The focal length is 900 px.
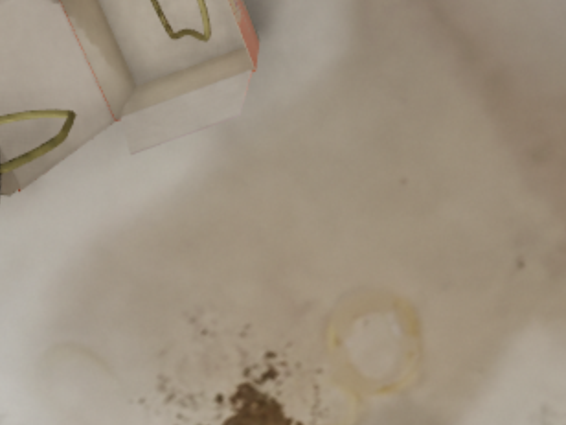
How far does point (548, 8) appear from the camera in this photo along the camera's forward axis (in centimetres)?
31.9

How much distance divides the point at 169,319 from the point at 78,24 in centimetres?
13.5

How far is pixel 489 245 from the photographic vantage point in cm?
35.5

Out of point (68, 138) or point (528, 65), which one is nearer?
point (68, 138)

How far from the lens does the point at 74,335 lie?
37.0 cm

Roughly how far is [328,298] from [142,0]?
0.449 feet

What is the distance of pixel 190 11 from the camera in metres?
0.316

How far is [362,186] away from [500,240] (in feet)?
0.197

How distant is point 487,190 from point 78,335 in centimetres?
17.5

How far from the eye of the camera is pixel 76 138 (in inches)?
10.61

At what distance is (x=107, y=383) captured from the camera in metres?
0.379

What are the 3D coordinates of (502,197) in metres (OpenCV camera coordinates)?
(0.086, -0.006, 0.347)

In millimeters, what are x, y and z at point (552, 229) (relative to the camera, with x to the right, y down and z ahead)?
(107, 7, 352)

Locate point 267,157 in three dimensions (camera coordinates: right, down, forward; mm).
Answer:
(-6, -21, 341)

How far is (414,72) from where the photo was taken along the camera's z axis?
1.077ft

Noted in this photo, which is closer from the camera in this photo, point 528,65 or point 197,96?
point 197,96

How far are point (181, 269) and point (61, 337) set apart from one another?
59mm

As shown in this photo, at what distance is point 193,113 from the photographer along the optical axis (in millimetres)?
275

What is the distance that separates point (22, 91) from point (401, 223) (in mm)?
158

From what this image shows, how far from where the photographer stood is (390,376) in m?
0.378
